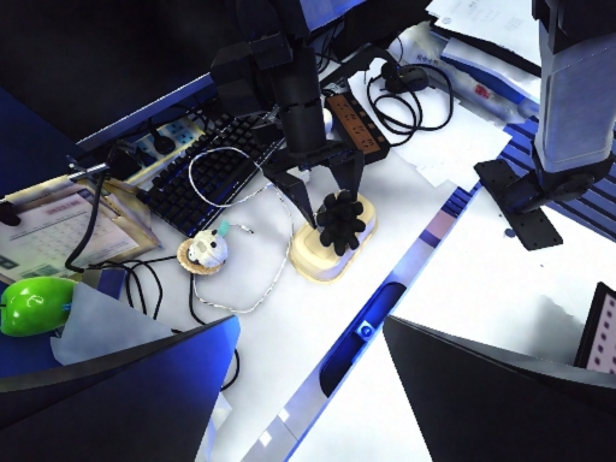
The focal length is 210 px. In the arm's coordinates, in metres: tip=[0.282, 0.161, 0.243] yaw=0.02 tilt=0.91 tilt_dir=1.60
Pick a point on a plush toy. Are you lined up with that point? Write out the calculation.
Plush toy: pixel (211, 247)
Where the gripper would land, going straight down: (309, 319)
Offset right in the picture: about -0.153 m
Offset up in the picture: about 0.103 m
Picture right, in the arm's axes = (cos(yaw), sin(yaw)) = (cos(0.02), sin(0.02)) = (1.000, 0.020)
Picture up, in the arm's axes = (-sin(yaw), cos(yaw)) = (-0.020, 1.000)
Move = offset right * picture right + offset up * picture up = -0.153 * (1.000, 0.020) + 0.103 * (-0.020, 1.000) = (-0.155, 0.100) m
Goal = tip + move = (0.282, 0.161) + (-0.155, 0.100) = (0.127, 0.261) m
Length of the move = sqrt((-0.155)^2 + 0.100^2) = 0.184 m
Lined up (within 0.02 m)? 0.184 >= 0.02, so no
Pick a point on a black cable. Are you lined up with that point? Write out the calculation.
Black cable: pixel (88, 234)
Where the gripper would land, going straight down: (309, 319)
Offset right in the picture: about -0.296 m
Offset up in the picture: about 0.105 m
Picture right, in the arm's axes = (cos(yaw), sin(yaw)) = (cos(0.02), sin(0.02)) = (1.000, 0.020)
Picture up, in the arm's axes = (-sin(yaw), cos(yaw)) = (-0.020, 1.000)
Move = offset right * picture right + offset up * picture up = -0.296 * (1.000, 0.020) + 0.105 * (-0.020, 1.000) = (-0.298, 0.099) m
Goal = tip + move = (0.282, 0.161) + (-0.298, 0.099) = (-0.016, 0.260) m
Length of the move = sqrt((-0.298)^2 + 0.099^2) = 0.314 m
Lined up (within 0.02 m)? 0.314 >= 0.02, so no
